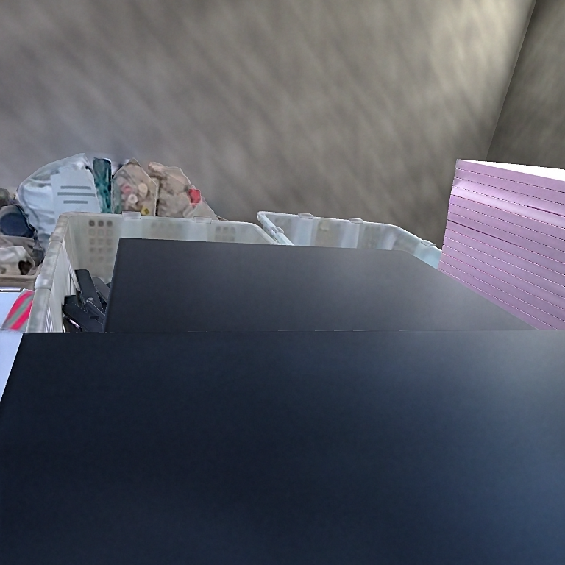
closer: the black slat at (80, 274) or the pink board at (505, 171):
The pink board.
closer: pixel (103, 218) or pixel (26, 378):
Pixel (26, 378).
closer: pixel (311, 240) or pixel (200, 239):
Pixel (200, 239).
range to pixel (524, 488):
107 millimeters.
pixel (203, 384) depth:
122 millimeters.
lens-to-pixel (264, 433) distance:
109 millimeters.
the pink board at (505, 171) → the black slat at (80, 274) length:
606 millimeters.
